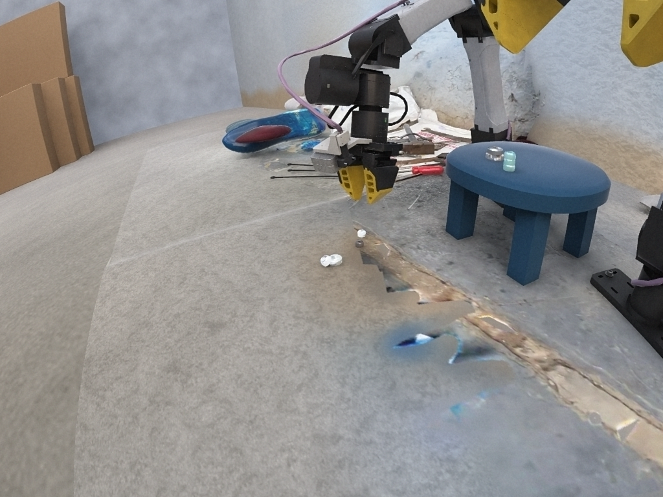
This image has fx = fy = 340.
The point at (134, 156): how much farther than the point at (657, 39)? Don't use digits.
One thousand six hundred fifty-one millimetres.
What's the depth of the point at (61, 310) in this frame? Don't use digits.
Four hundred fifty millimetres.
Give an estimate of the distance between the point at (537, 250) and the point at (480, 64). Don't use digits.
Three hundred eighty millimetres.
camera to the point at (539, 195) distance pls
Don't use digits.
Three hundred forty-seven millimetres.
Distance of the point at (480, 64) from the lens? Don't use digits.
Five hundred forty-two millimetres.
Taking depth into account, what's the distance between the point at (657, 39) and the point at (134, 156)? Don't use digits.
Two thousand one hundred twenty-nine millimetres.
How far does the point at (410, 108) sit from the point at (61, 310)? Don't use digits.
One thousand three hundred eighty-nine millimetres.
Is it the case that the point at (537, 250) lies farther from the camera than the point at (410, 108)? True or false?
False.
